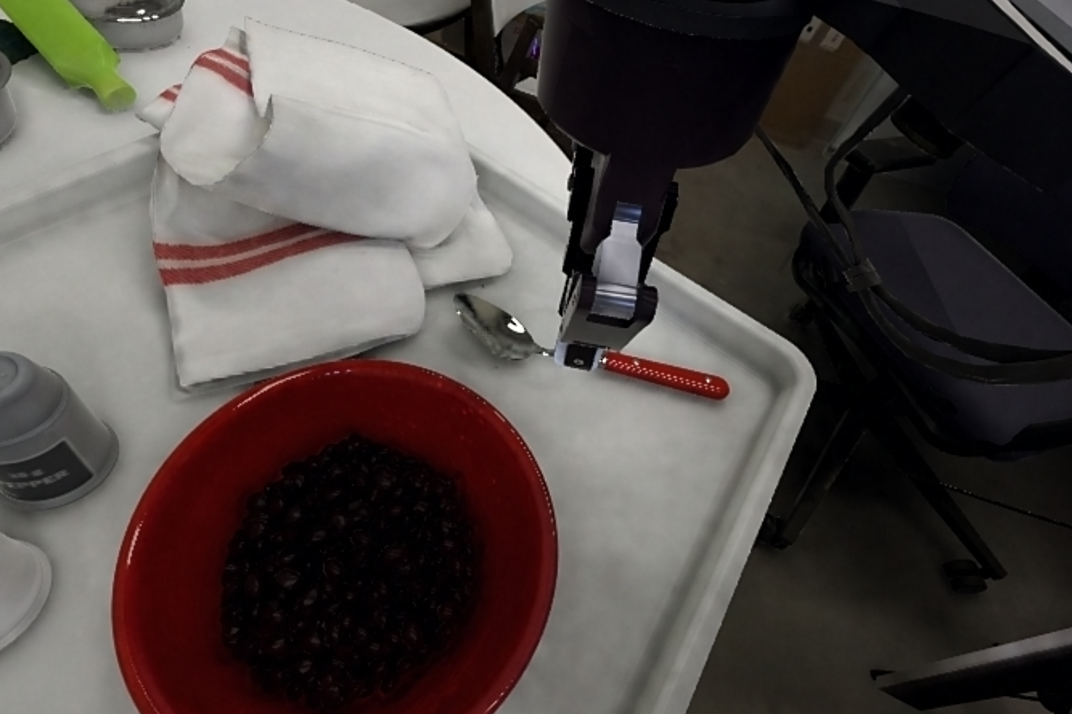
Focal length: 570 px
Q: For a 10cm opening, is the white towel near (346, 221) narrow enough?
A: No
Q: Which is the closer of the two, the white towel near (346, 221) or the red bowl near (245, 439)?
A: The red bowl is nearer the lens.
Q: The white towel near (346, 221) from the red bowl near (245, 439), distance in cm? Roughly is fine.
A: Estimated: 15cm.
